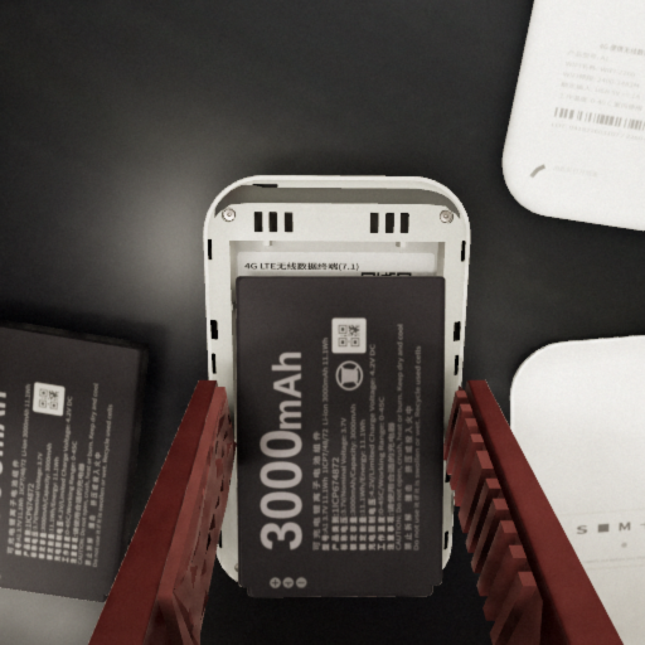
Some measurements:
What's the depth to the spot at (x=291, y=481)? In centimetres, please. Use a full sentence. From the viewpoint of this photo, the spot at (x=291, y=481) is 10.7 cm away.
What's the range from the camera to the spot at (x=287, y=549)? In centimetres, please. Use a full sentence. The camera sees the spot at (x=287, y=549) at a depth of 10.8 cm.
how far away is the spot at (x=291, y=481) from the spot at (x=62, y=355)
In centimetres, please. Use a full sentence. The distance separating the spot at (x=62, y=355) and the spot at (x=291, y=481) is roughly 6.6 cm.
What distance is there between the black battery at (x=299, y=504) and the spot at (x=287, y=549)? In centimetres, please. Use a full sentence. Taking depth into account, the black battery at (x=299, y=504) and the spot at (x=287, y=549) are 1.1 cm apart.
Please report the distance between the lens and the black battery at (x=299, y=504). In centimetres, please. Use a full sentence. From the lens, the black battery at (x=299, y=504) is about 10.7 cm away.
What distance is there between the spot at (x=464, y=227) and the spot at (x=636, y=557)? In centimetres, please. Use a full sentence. The real-world distance between the spot at (x=464, y=227) and the spot at (x=636, y=557) is approximately 11.2 cm.
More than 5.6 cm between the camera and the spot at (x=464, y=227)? Yes.
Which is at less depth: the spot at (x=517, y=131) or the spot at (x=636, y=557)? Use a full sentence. Of the spot at (x=517, y=131) and the spot at (x=636, y=557), the one in front from the camera's view is the spot at (x=517, y=131).
